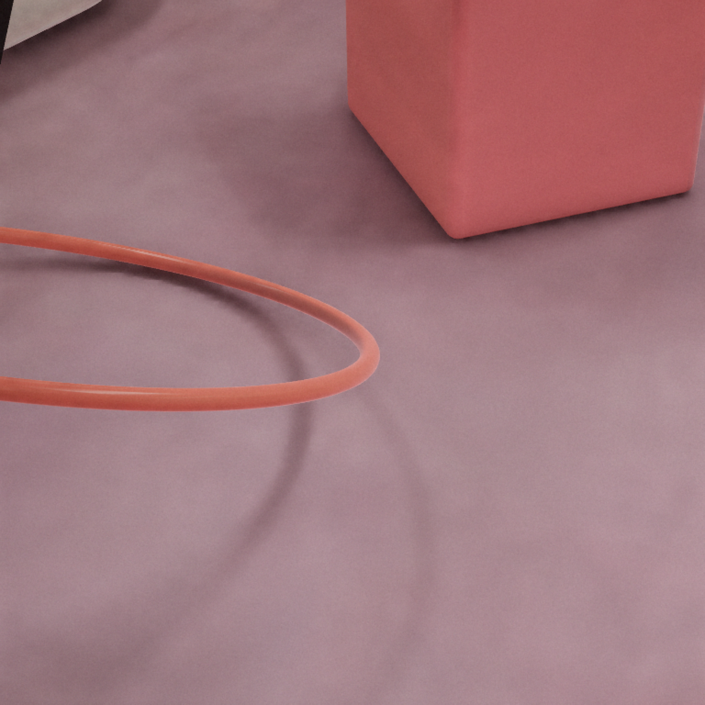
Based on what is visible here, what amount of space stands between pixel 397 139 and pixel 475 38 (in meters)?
0.056

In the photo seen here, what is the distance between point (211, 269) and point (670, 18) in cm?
12.0

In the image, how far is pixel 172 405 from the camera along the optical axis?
27.2 cm

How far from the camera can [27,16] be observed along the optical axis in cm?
46.6

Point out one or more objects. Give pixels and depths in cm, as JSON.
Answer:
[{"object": "orange ring", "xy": [151, 259], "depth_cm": 39.7}]

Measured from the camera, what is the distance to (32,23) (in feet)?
1.541

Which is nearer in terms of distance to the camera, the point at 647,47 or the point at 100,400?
the point at 100,400

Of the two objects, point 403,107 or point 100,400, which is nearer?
point 100,400

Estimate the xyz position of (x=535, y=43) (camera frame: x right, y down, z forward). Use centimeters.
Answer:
(4.1, -6.9, 37.6)

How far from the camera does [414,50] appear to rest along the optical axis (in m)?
0.394

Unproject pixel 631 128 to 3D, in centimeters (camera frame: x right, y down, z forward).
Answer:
(6.6, -5.3, 40.1)

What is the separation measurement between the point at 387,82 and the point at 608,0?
6.5cm

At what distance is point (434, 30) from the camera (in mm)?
380

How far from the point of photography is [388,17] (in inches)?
15.92

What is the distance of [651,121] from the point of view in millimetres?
401

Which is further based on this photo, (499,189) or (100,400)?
(499,189)

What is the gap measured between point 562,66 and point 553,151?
0.076 ft

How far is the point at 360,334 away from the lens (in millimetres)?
344
